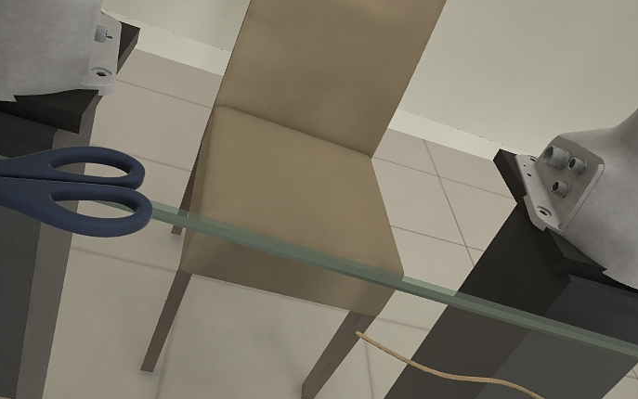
camera distance: the spot at column 231, row 101 less than the scissors at pixel column 21, row 174? Answer: no
Need depth of the spot at column 94, row 5 from the camera. Report lengths in m. Digits only. Answer: 0.437
Length of the straight line joining the spot at column 40, row 169 and the spot at column 231, row 101? Report lengths in m. Digits only. Answer: 1.017
I'm wondering how far the scissors at pixel column 21, row 174 is from the spot at column 278, row 19. Report lengths in m. Digits only. Answer: 1.006
If I'm looking through this camera, how far away is the spot at column 278, row 19? Report lengths in m. Digits only. Answer: 1.224
Along the viewing direction, how far away is the spot at column 348, row 253? Report lengths in m. Digits only. Answer: 1.043
Would you say the spot at column 32, row 80 sits under 0.3 m away from the camera? Answer: no
